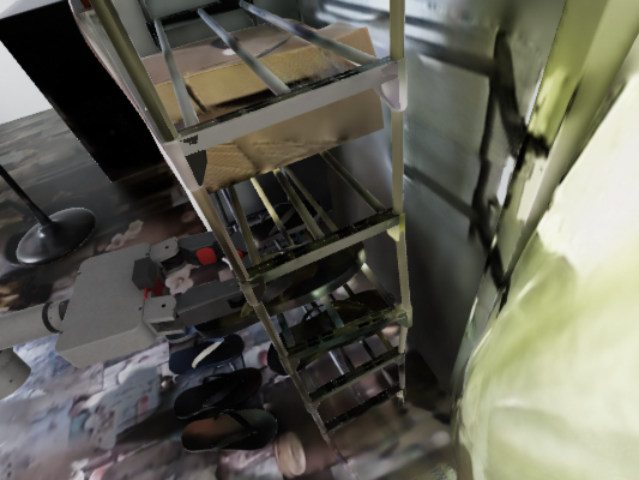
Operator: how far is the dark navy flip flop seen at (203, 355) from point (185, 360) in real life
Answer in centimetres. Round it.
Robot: 9 cm
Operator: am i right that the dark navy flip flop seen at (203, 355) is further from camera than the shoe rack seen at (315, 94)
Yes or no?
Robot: Yes
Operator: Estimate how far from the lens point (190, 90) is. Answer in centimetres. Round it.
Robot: 40 cm
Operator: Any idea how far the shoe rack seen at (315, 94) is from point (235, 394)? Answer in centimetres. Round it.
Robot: 88 cm
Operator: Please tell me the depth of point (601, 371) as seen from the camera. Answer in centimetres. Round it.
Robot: 31 cm
